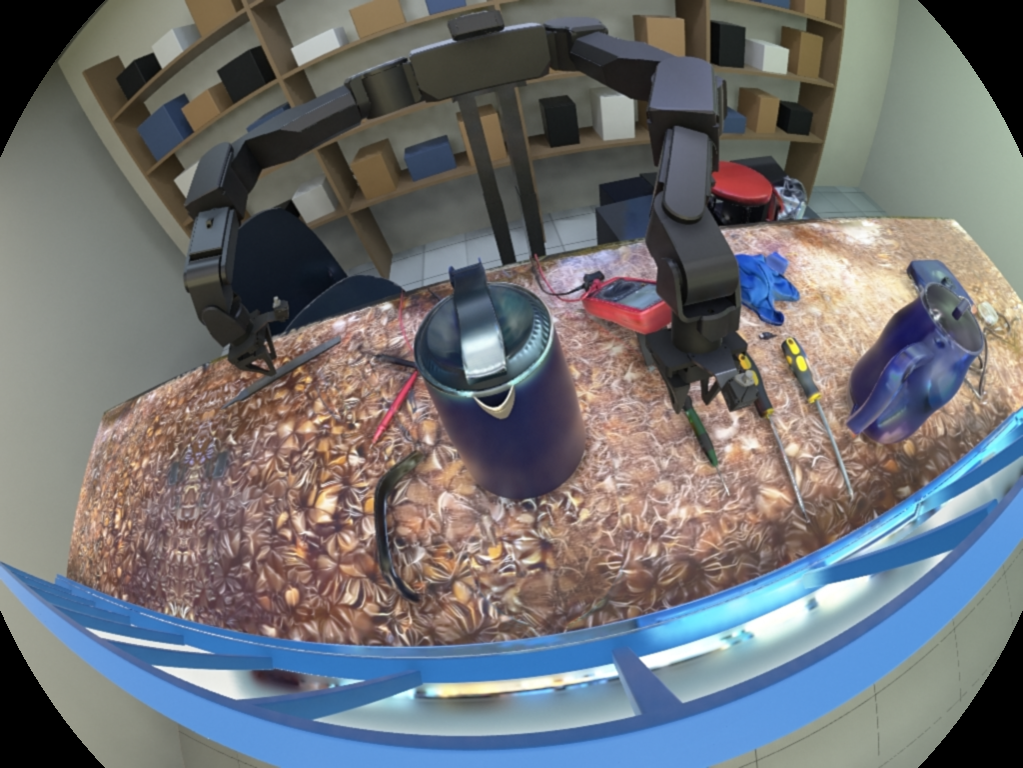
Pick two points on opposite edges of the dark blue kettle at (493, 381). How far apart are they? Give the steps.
True size ≈ 12.2 cm
Endpoints: (432, 402), (565, 357)
Size in the image = √((565 - 432)² + (402 - 357)²) = 140 px
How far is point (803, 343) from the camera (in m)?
0.49
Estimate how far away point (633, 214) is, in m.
1.22
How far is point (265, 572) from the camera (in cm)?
45.1
